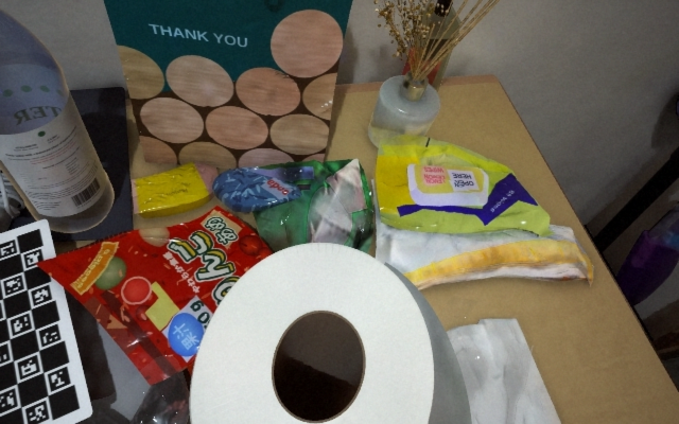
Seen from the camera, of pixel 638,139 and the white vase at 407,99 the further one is pixel 638,139.
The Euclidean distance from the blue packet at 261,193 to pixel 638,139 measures 99.4 centimetres.
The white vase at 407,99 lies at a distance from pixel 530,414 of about 36.8 centimetres.
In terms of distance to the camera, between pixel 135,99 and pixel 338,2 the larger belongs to pixel 135,99.
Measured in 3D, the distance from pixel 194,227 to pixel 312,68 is 19.6 centimetres.
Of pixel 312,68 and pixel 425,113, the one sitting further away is pixel 425,113.
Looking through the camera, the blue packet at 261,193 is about 52.5 centimetres away.
